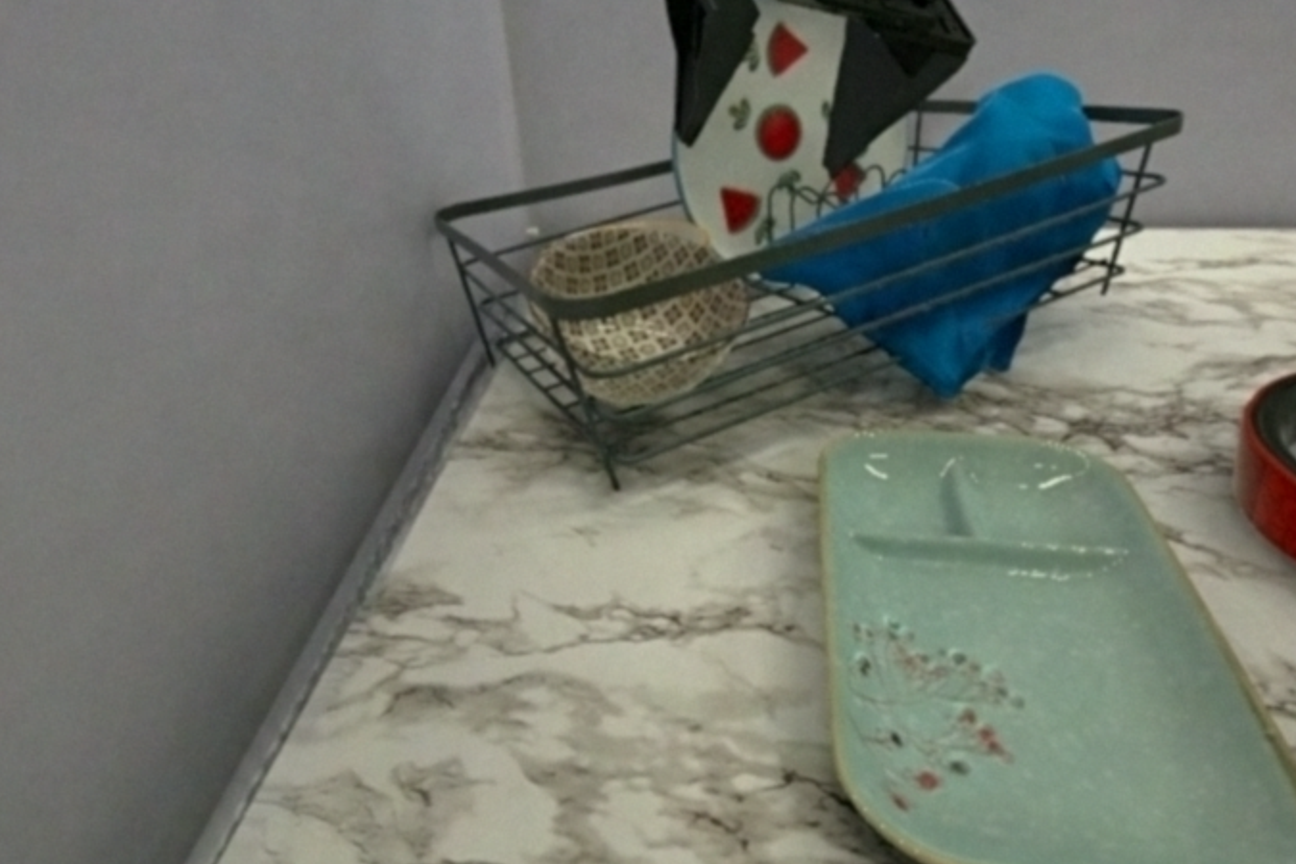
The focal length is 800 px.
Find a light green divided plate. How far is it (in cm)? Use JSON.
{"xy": [968, 598], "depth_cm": 32.3}
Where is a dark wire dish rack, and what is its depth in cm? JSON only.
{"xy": [586, 310], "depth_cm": 32.7}
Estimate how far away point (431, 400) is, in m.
0.52
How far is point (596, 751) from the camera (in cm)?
28.2
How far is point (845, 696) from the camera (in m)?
0.27
